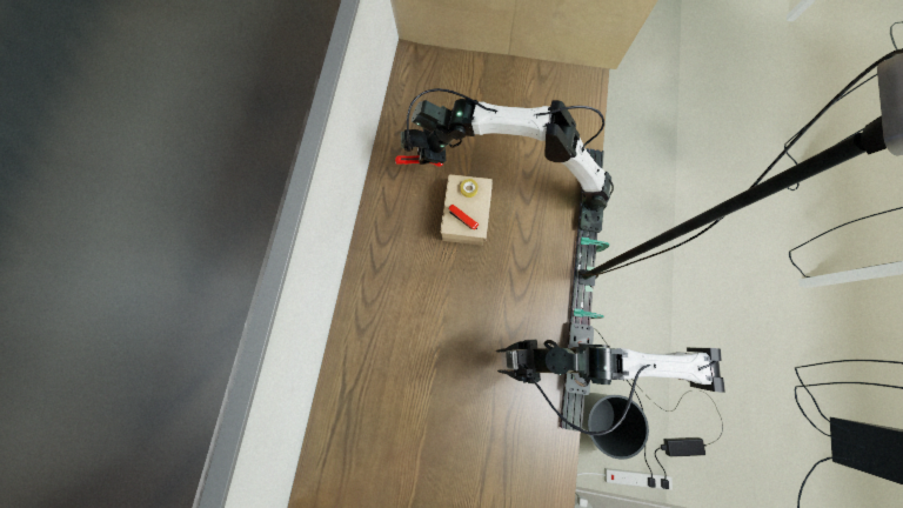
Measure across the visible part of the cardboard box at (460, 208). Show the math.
Actual size ≈ 13.9 cm
Edge pixels: (444, 207), (489, 212)
Size in the image = √((489 − 444)² + (212 − 207)²) = 45 px
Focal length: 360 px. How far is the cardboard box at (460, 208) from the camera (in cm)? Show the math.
Depth = focal length × actual size / size in the image = 360 × 13.9 / 45 = 111.2 cm
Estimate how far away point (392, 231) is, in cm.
122.2
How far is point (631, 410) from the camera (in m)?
1.587
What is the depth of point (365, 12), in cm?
103.7
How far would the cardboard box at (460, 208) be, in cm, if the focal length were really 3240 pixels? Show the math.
Depth = focal length × actual size / size in the image = 3240 × 13.9 / 45 = 1000.8 cm
